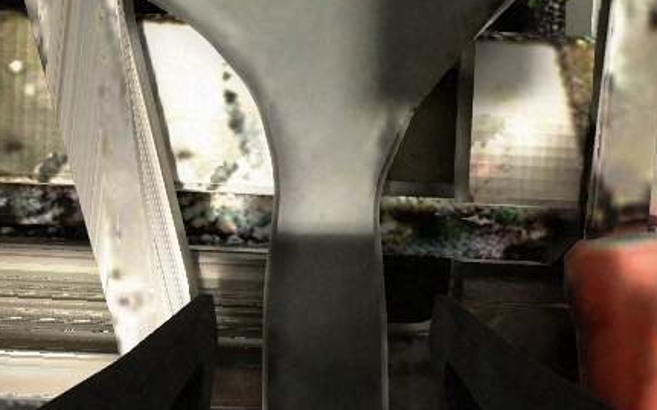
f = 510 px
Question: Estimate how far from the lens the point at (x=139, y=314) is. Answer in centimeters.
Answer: around 12.8 cm

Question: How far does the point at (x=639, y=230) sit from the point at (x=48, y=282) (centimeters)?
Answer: around 15.3 cm

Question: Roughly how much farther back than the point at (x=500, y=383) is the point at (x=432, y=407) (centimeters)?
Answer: around 6.0 cm

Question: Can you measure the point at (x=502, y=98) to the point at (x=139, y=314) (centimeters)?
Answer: around 11.0 cm

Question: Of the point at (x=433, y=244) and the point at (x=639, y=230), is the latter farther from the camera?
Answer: nope

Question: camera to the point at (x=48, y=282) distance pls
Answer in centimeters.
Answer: around 13.7 cm

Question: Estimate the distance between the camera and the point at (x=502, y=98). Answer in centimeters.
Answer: around 13.7 cm

